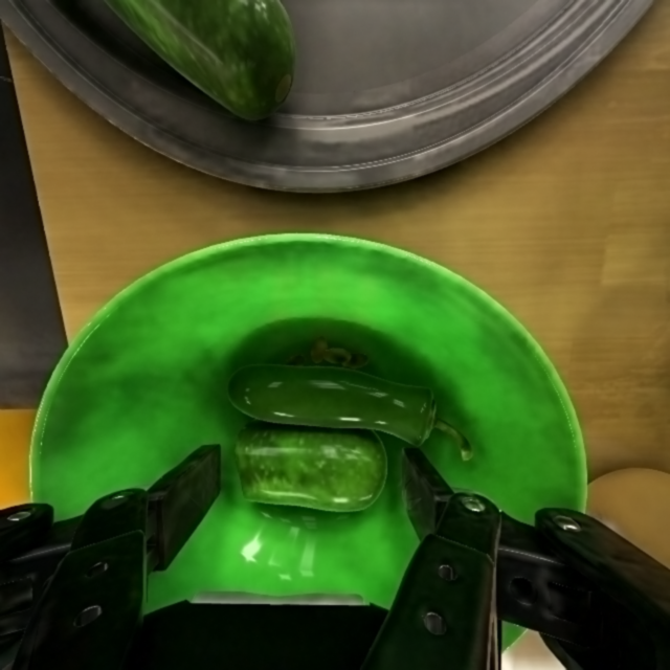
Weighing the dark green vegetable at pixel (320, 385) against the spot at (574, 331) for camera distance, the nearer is the dark green vegetable at pixel (320, 385).
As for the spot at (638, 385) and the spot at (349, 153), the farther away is the spot at (638, 385).
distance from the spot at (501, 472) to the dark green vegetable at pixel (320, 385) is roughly 2.9 in
